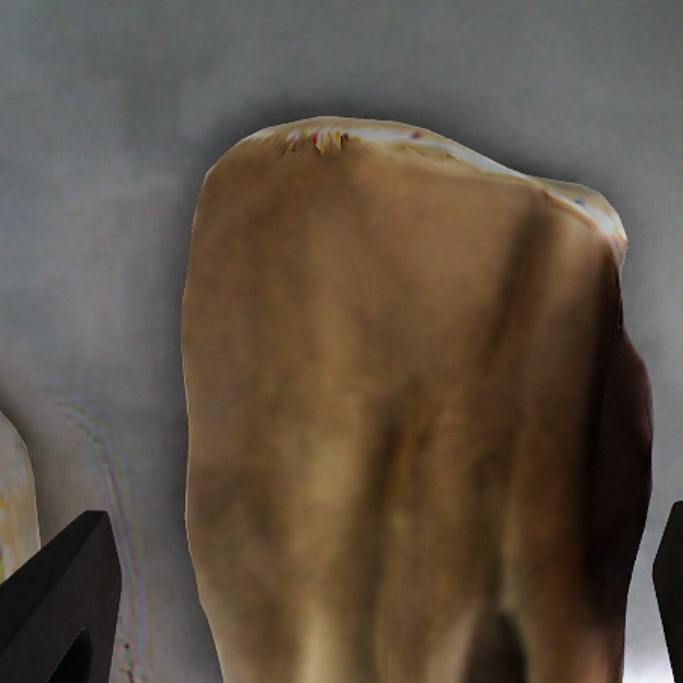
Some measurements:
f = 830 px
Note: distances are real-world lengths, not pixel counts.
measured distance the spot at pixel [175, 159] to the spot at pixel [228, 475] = 5.2 cm
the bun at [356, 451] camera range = 10.8 cm
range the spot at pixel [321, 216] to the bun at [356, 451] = 3.1 cm
